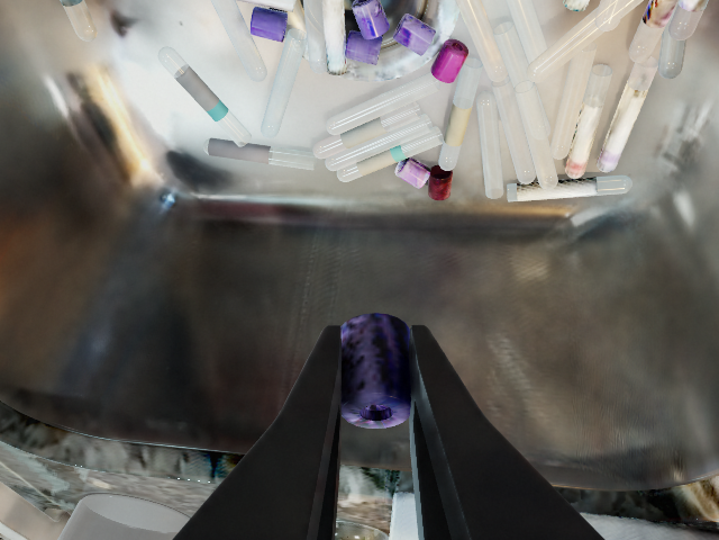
- the clear tube beige label near (384, 122) or the loose sample tube near (685, 21) nearer to camera
A: the loose sample tube
B: the clear tube beige label
- A
- Give the depth of point (98, 197) relative to the camera.
A: 0.433 m
B: 0.728 m
- A
- How far is point (303, 178) from where the picture was taken?
A: 0.958 m
B: 0.445 m
C: 0.653 m
D: 1.405 m
- B
- Which is at less depth: point (617, 516) or point (684, 271)?
A: point (617, 516)
B: point (684, 271)
- A
- I'm trying to figure out if point (490, 487) or point (619, 92) is closer to the camera. Which?
A: point (490, 487)
B: point (619, 92)
- A
- How far do you reckon the clear tube beige label near (384, 122) is from the loose sample tube near (685, 21)?
A: 0.169 m
B: 0.251 m
- A
- Let me know the depth of point (692, 347).
A: 0.157 m
B: 0.073 m
C: 0.337 m
D: 0.034 m
- C
